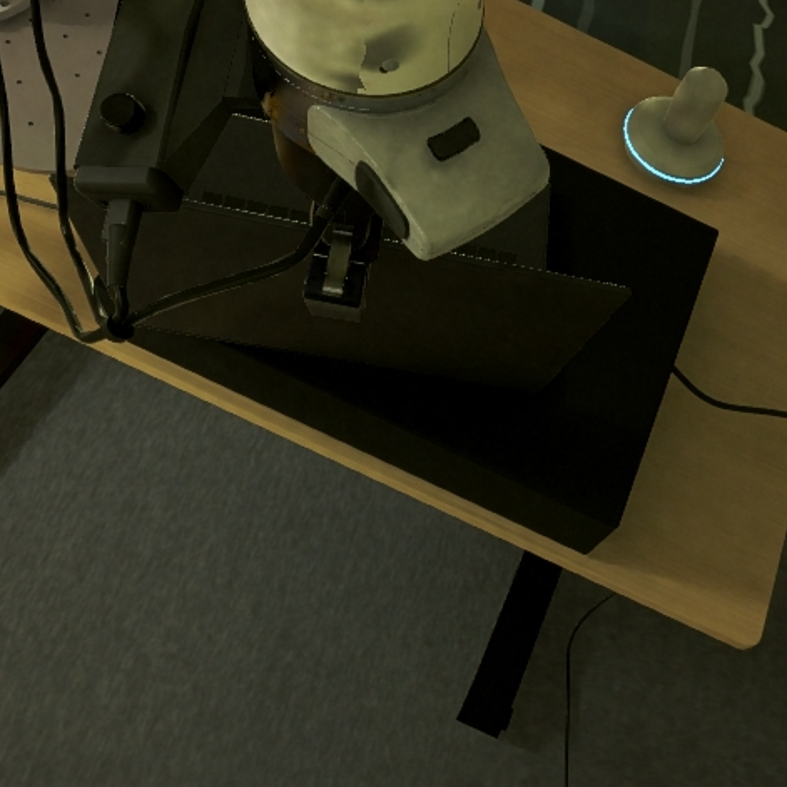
The real-world width of the night light is close to 4 in.
